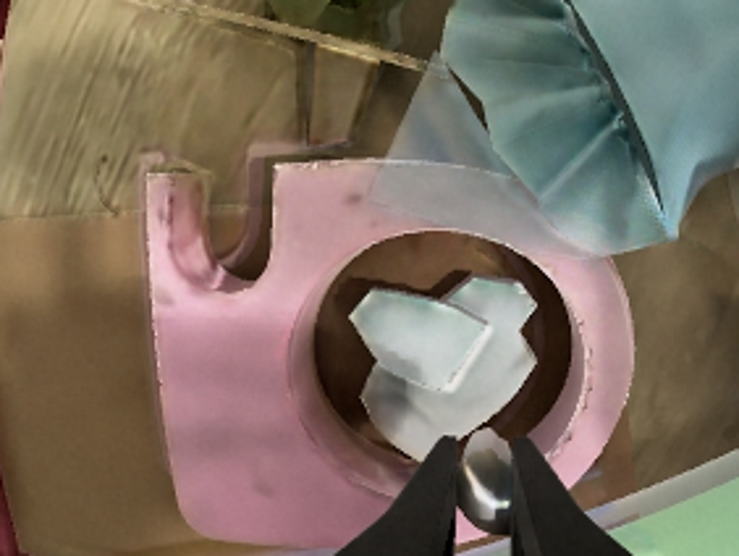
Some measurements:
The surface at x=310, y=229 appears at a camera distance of 14.0cm.
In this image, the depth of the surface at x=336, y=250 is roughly 13.9cm.
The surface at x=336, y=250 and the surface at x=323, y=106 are 3.9cm apart.
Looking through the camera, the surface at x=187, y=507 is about 15.7cm away.
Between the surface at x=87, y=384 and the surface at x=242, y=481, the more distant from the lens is the surface at x=87, y=384.
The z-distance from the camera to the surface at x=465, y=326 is 14.3cm.
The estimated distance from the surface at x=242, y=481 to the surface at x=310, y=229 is 6.7cm.
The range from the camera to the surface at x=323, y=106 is 15.2cm.
